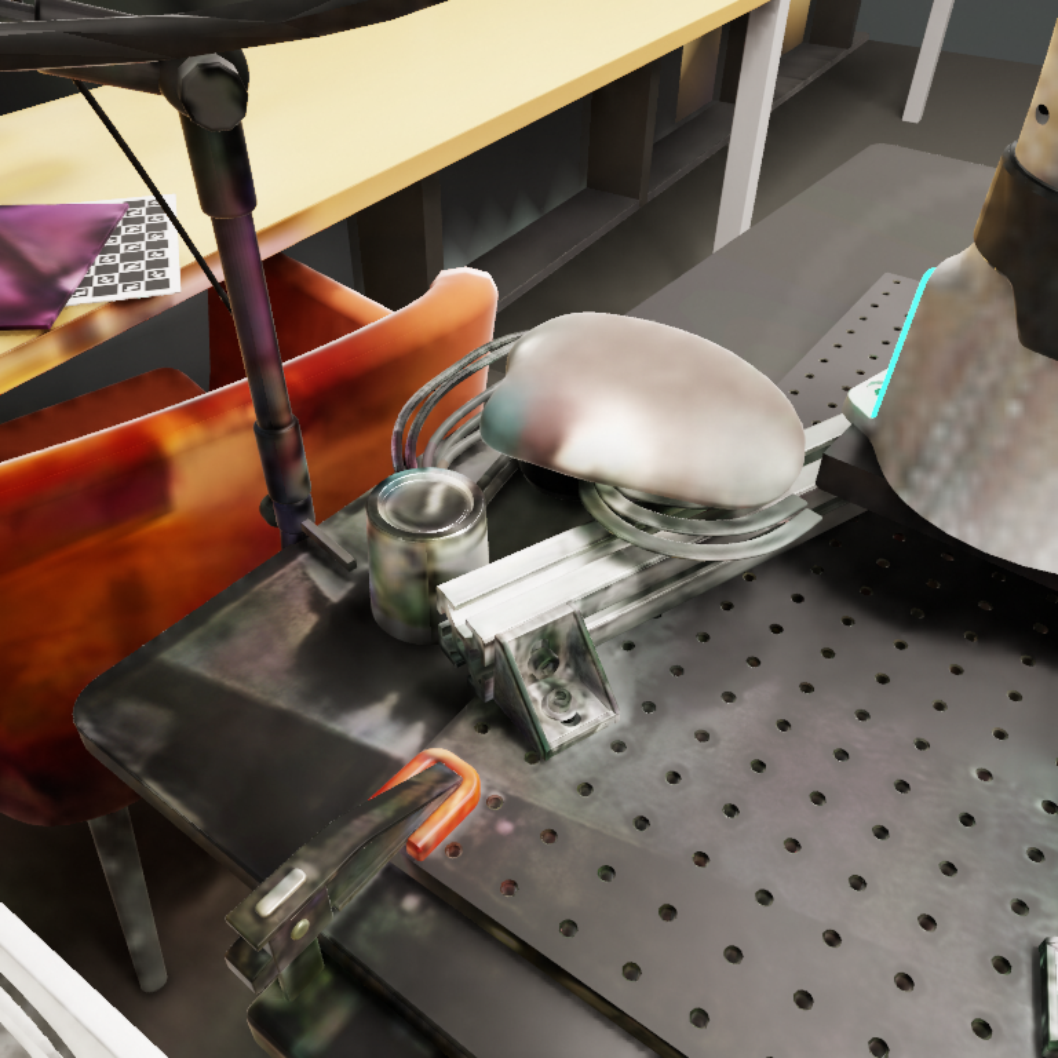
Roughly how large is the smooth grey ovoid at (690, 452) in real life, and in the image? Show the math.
Actual size ≈ 16.8 cm
Endpoints: (507, 361), (822, 518)
Size in the image = √((822 − 507)² + (518 − 361)²) = 352 px
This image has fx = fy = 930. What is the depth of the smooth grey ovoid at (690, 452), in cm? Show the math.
Distance = focal length × actual size / size in the image = 930 × 16.8 / 352 = 44.4 cm
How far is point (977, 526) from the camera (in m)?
0.392
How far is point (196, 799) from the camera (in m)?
0.371
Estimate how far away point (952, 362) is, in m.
0.391
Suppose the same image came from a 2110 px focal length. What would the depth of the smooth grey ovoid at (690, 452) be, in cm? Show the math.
Distance = focal length × actual size / size in the image = 2110 × 16.8 / 352 = 100.7 cm
